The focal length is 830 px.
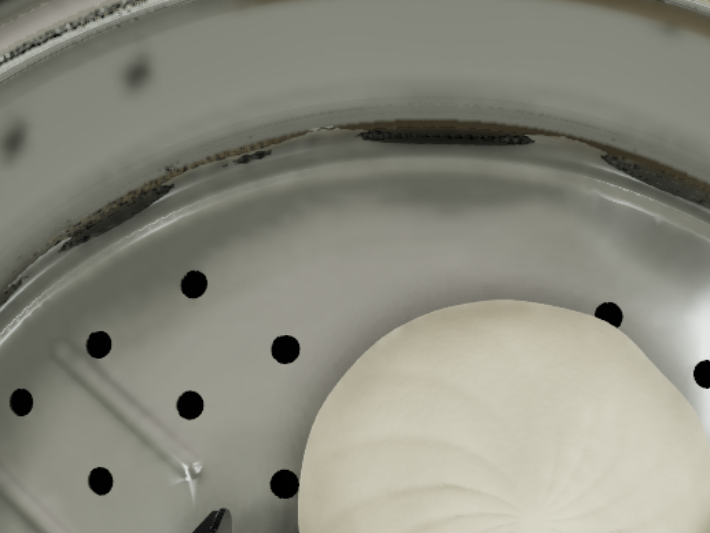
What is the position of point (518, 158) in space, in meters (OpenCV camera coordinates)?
(0.033, -0.022, 0.164)

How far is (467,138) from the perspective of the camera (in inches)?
6.51

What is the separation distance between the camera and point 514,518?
10.1 cm

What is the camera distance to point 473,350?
4.70 inches

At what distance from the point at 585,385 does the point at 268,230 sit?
0.076 metres

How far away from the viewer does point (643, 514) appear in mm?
106

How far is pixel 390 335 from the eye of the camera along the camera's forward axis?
0.447 ft

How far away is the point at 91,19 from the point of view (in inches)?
4.10

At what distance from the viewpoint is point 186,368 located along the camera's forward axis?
16.1 centimetres

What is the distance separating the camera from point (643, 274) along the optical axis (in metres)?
0.157

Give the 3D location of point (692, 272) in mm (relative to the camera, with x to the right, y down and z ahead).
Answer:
(67, 0, 156)
